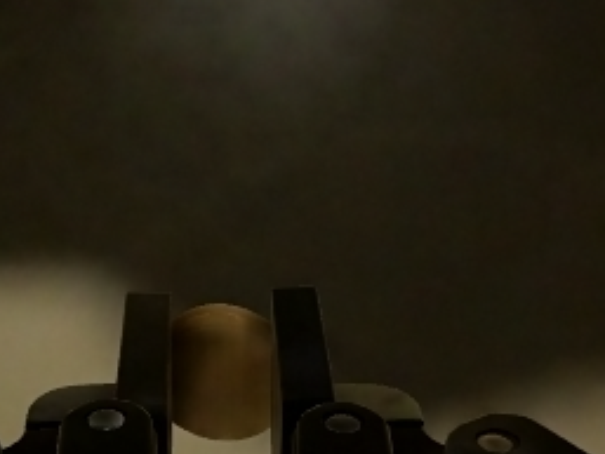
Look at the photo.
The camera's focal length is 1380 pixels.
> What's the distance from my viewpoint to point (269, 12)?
Looks like 301 millimetres.
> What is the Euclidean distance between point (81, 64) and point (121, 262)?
50 millimetres
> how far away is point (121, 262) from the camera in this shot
The camera is 326 millimetres from point (121, 262).
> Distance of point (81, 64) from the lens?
Somewhere near 304 millimetres.
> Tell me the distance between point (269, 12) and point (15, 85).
Just about 59 millimetres.
